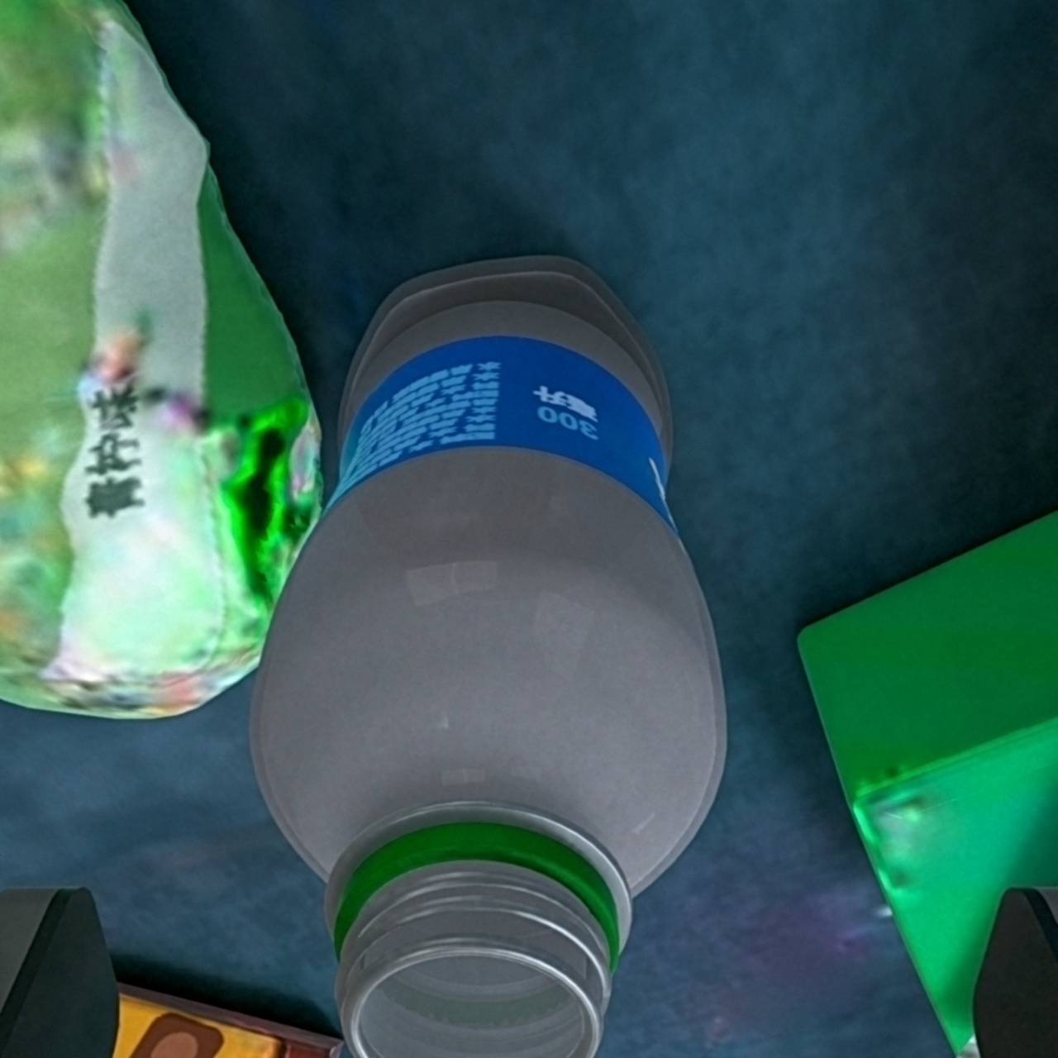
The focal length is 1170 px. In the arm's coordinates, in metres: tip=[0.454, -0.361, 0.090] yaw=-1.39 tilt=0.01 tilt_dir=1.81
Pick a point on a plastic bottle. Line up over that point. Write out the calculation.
Plastic bottle: pixel (439, 798)
Spot straight below the gripper: (543, 448)
Error right in the picture ~ -0.011 m
Error up in the picture ~ 0.006 m (measured in the arm's xy plane; from this camera angle, the point appears below the landing spot)
Picture right, in the arm's axes = (cos(yaw), sin(yaw)) = (cos(-1.39), sin(-1.39)) = (0.180, -0.984)
Picture up, in the arm's axes = (-sin(yaw), cos(yaw)) = (0.984, 0.180)
Move = error right * picture right + error up * picture up = -0.011 * (0.180, -0.984) + 0.006 * (0.984, 0.180) = (0.004, 0.012) m
Goal = tip + move = (0.454, -0.361) + (0.004, 0.012) = (0.458, -0.349) m
Length of the move = sqrt(0.004**2 + 0.012**2) = 0.013 m
Lined up to begin with (within 0.02 m)? 0.013 < 0.02, so yes
